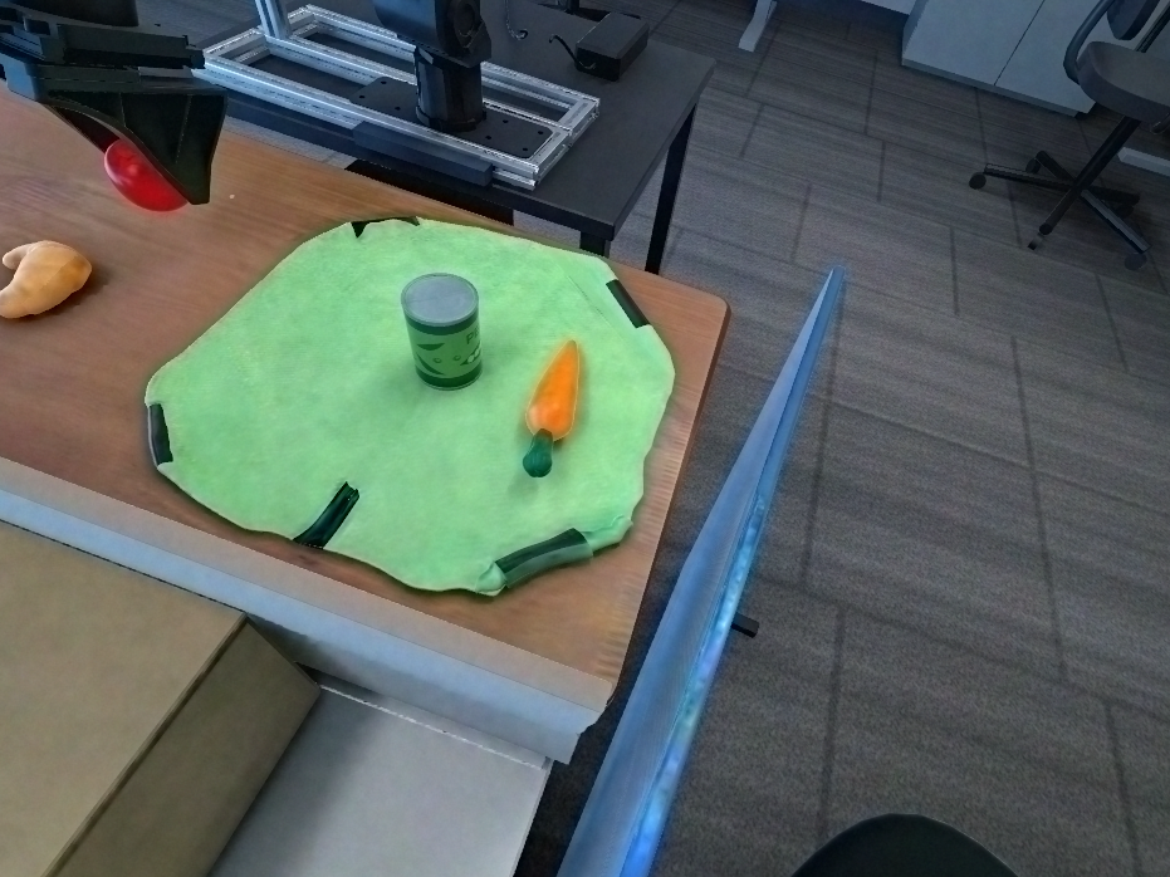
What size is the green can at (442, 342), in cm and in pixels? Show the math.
Real size ≈ 7.4 cm
Opposite edges: (437, 272), (446, 390)
Size in the image = √((446 − 437)² + (390 − 272)²) = 118 px
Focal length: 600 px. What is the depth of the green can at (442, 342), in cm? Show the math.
Distance from the camera = focal length × real size ÷ size in the image = 600 × 7.4 ÷ 118 = 37.6 cm
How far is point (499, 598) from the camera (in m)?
0.315
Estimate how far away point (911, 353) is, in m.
1.592
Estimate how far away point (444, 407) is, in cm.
38.1
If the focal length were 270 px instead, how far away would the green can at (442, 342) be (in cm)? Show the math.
Distance from the camera = focal length × real size ÷ size in the image = 270 × 7.4 ÷ 118 = 16.9 cm
